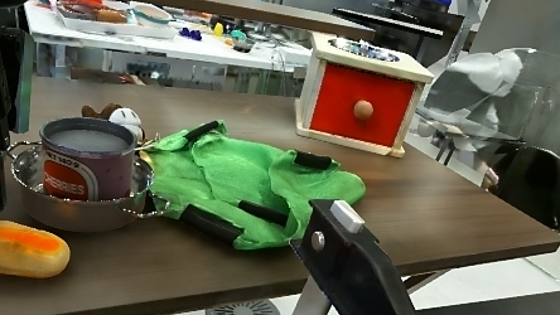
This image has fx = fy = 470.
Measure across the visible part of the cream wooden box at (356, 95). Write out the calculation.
Actual size ≈ 16.2 cm
Edge pixels: (304, 83), (415, 109)
Size in pixels = √((415 − 304)² + (109 − 83)²) = 114 px
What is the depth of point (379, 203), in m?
0.486
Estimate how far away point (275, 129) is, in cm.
62.2
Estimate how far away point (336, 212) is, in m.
0.186
